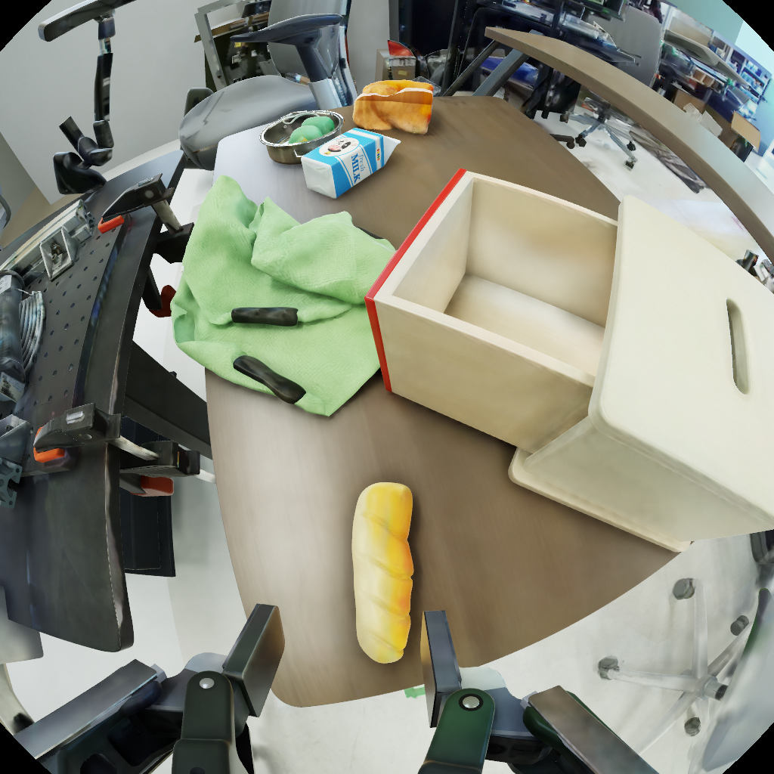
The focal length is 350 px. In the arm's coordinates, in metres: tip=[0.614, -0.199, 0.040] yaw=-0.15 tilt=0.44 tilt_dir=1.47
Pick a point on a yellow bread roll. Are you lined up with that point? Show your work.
Yellow bread roll: pixel (373, 539)
Where the gripper would land: (363, 601)
Offset right in the picture ≈ 0.005 m
Offset up in the picture ≈ 0.032 m
Picture right, in the arm's axes = (cos(yaw), sin(yaw)) = (cos(-0.15), sin(-0.15)) = (0.989, -0.149)
Picture up, in the arm's axes = (-sin(yaw), cos(yaw)) = (0.149, 0.989)
Move = offset right × picture right + offset up × picture up = 0.005 × (0.989, -0.149) + 0.032 × (0.149, 0.989) = (0.010, 0.031) m
Goal = tip + move = (0.614, -0.199) + (0.010, 0.031) = (0.624, -0.168) m
Distance to move = √(0.010² + 0.031²) = 0.033 m
Lined up (within 0.02 m)? 0.033 ≥ 0.02, so no
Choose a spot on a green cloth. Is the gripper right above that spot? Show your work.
Green cloth: pixel (265, 322)
Where the gripper would land: (363, 601)
Offset right in the picture ≈ -0.072 m
Offset up in the picture ≈ 0.170 m
Picture right, in the arm's axes = (cos(yaw), sin(yaw)) = (cos(-0.15), sin(-0.15)) = (0.989, -0.149)
Picture up, in the arm's axes = (-sin(yaw), cos(yaw)) = (0.149, 0.989)
Move = offset right × picture right + offset up × picture up = -0.072 × (0.989, -0.149) + 0.170 × (0.149, 0.989) = (-0.046, 0.179) m
Goal = tip + move = (0.614, -0.199) + (-0.046, 0.179) = (0.568, -0.020) m
Distance to move = √((-0.046)² + 0.179²) = 0.185 m
Lined up (within 0.02 m)? 0.185 ≥ 0.02, so no
